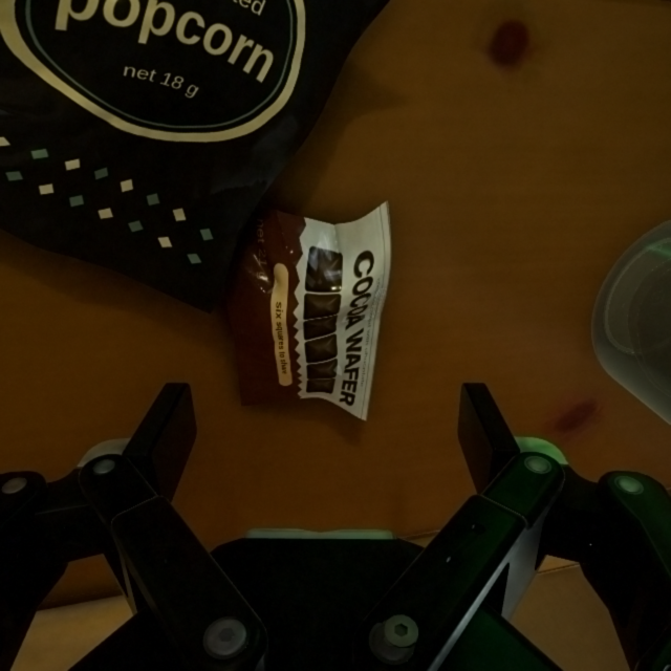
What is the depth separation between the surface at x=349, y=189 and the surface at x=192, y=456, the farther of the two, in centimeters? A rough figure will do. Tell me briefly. My estimate is 4 centimetres.
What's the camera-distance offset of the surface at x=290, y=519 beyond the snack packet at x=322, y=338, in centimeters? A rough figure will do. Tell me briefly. 9 centimetres farther.
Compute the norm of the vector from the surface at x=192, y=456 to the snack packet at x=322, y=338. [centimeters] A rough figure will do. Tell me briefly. They're about 11 centimetres apart.
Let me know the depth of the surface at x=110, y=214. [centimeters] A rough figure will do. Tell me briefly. Estimated at 18 centimetres.
